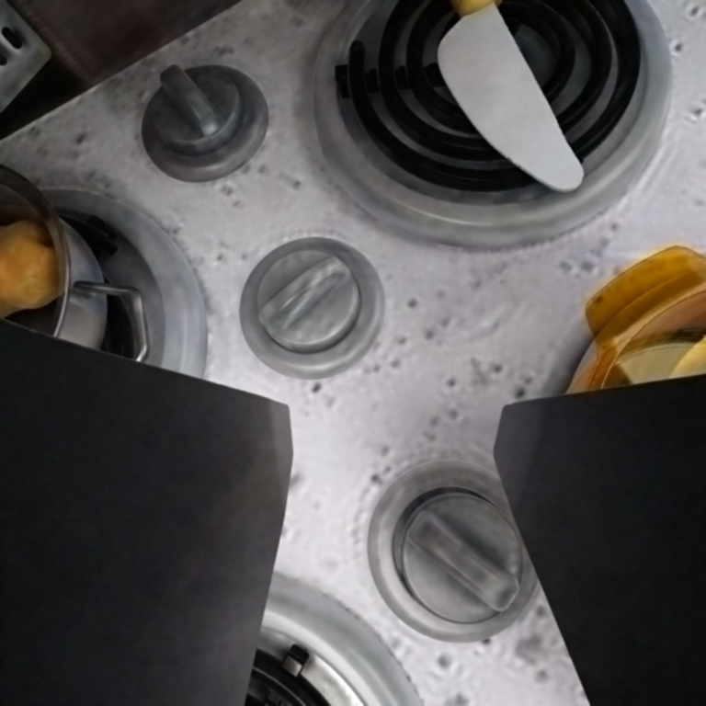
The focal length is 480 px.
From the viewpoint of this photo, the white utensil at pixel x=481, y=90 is 16.5 centimeters away.
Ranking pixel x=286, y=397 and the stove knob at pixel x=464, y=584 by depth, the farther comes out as pixel x=286, y=397.
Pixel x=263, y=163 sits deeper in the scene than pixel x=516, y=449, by 12.1 centimeters.
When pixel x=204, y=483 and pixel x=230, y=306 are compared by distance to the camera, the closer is pixel x=204, y=483.
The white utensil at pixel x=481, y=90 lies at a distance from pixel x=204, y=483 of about 17.1 centimeters.
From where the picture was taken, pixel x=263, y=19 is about 21.1 centimeters away.
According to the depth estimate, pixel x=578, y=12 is 17.2 centimeters from the camera.
